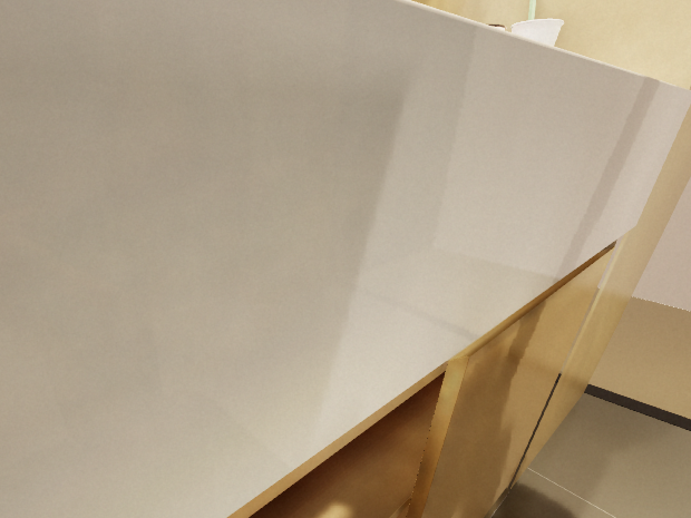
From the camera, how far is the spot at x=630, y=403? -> Roughly 141.6 cm from the viewpoint.
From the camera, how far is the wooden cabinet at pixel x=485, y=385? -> Roughly 45.8 cm from the viewpoint.
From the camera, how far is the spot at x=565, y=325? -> Roughly 71.2 cm from the viewpoint.
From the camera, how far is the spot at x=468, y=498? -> Roughly 63.3 cm from the viewpoint.
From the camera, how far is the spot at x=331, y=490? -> Roughly 47.1 cm from the viewpoint.
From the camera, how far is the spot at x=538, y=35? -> Roughly 74.2 cm from the viewpoint.
